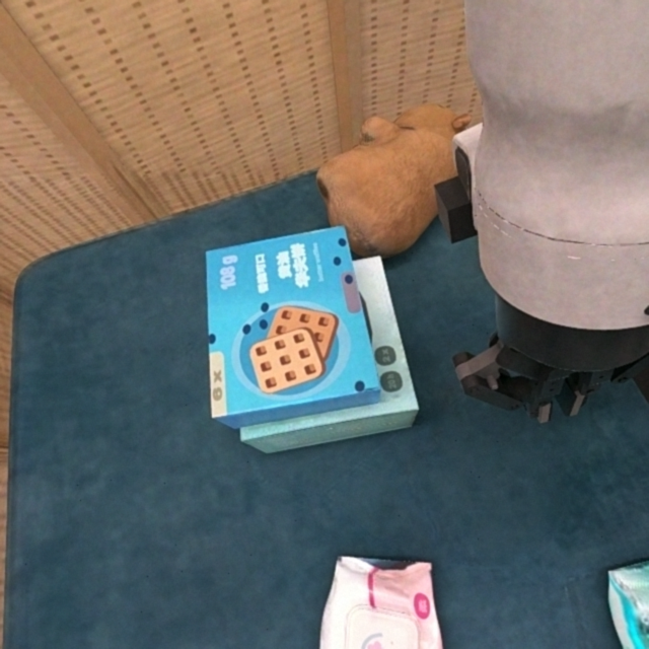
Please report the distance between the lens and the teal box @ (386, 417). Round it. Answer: 14 inches
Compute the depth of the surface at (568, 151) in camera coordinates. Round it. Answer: 4 inches
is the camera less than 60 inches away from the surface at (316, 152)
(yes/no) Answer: Yes
